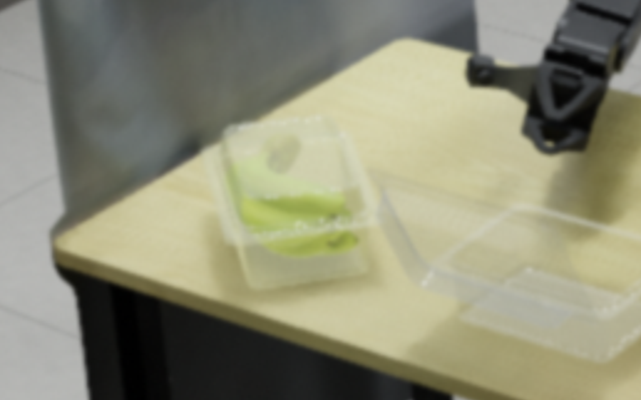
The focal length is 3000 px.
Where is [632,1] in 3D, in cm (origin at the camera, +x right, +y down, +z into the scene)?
(33.1, -21.1, 317.5)

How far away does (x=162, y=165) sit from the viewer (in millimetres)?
3198

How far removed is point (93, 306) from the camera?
3.15 metres

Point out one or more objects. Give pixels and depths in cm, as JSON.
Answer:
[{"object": "clear plastic clamshell container", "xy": [262, 202], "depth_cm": 290.8}]

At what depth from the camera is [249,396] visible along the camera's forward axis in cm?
346.1

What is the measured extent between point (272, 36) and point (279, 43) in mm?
21

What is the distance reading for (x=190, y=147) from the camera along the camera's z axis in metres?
3.23

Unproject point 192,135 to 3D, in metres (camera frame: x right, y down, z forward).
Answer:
(-0.137, -0.069, 3.215)

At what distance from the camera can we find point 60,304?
4517 mm

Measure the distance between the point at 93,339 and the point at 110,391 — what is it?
3.26 inches

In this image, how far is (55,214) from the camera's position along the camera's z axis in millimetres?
4786

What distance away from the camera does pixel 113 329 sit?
3195 millimetres

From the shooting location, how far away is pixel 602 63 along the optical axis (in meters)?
2.98
